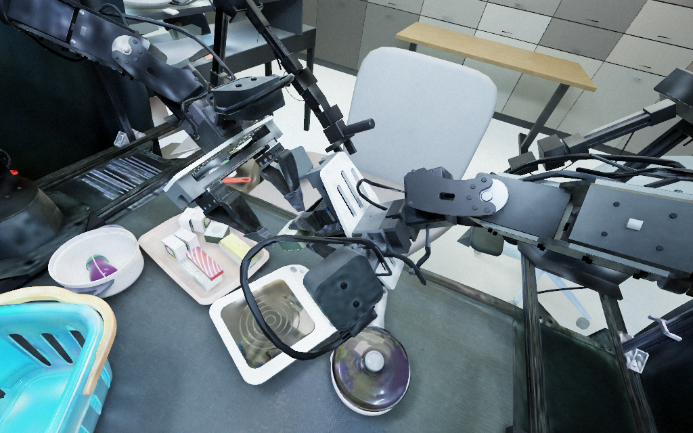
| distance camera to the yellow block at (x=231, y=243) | 0.554 meters |
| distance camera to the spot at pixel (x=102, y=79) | 0.642 meters |
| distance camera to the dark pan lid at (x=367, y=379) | 0.411 meters |
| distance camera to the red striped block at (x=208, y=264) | 0.516 meters |
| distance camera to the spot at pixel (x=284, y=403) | 0.414 meters |
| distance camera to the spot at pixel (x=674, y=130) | 0.492 meters |
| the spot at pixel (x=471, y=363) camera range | 0.494 meters |
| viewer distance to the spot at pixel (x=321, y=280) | 0.201 meters |
